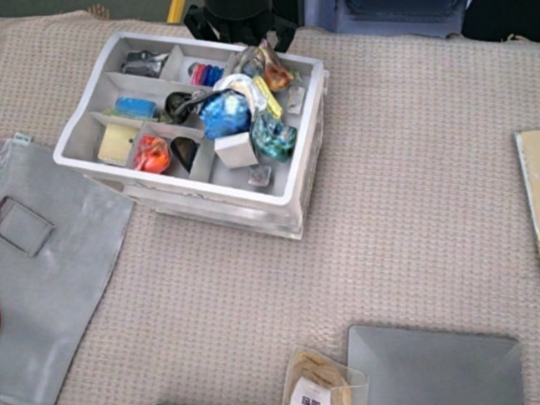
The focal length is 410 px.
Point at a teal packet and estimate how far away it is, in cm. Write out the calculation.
Position in the image: (276, 136)
Edges: (253, 126), (293, 149)
Apparent size = sqrt((293 - 253)**2 + (149 - 126)**2) = 46 px
True size ~ 4.2 cm
Distance = focal length * true size / apparent size = 410 * 4.2 / 46 = 37.4 cm
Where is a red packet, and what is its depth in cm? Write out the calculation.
Position in the image: (157, 151)
Edges: (136, 150), (170, 160)
Apparent size = sqrt((170 - 136)**2 + (160 - 150)**2) = 35 px
True size ~ 3.1 cm
Distance = focal length * true size / apparent size = 410 * 3.1 / 35 = 36.3 cm
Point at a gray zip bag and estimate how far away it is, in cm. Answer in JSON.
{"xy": [17, 370], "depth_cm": 54.5}
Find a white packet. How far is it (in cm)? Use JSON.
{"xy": [247, 89], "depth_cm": 34.6}
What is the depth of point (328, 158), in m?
0.584
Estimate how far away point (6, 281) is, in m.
0.568
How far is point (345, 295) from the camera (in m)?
0.539
